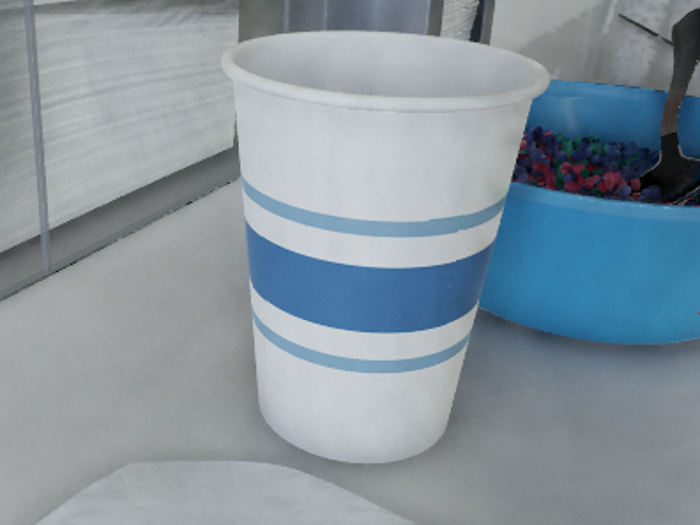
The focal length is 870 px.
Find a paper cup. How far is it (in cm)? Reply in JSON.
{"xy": [333, 297], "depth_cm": 23.1}
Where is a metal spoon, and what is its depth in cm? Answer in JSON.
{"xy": [674, 168], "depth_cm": 37.4}
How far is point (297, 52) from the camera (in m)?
0.28
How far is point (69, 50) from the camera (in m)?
0.37
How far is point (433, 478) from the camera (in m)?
0.25
